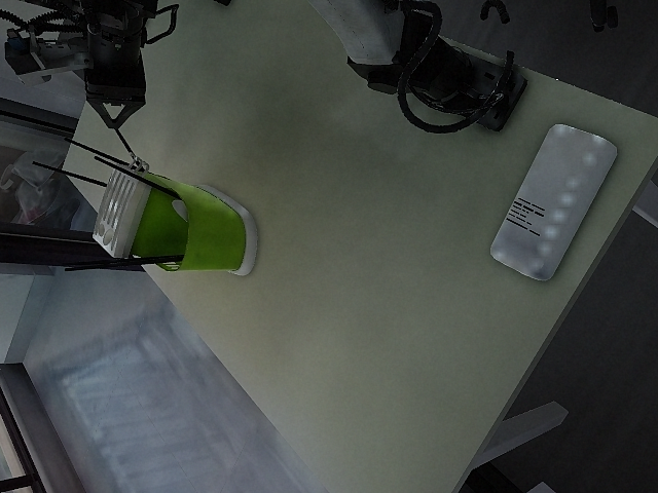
1. The white rounded slab at (575, 155) further away than the spot at pixel (442, 407)? Yes or no?
No.
2. So is the spot at pixel (301, 427) further from the camera than 200 cm, would you say? Yes or no?
No.
3. Which sits in front relative to the camera, the spot at pixel (581, 236) or the spot at pixel (328, 409)?
The spot at pixel (581, 236).
4. Depth of the spot at pixel (449, 323) from the viewer? Give it in cm. Round it.
Approximately 65 cm.
5. Depth of the spot at pixel (207, 296) from the viewer? Give it in cm. Round it.
Approximately 96 cm.
6. Measure how far the white rounded slab at (575, 155) and the spot at pixel (442, 407) are from each other. Give it in cm. Round it.
Approximately 33 cm.
7. If I'm looking through this camera, how far away is the spot at pixel (210, 113)? Give it in cm. Round it.
Approximately 101 cm.
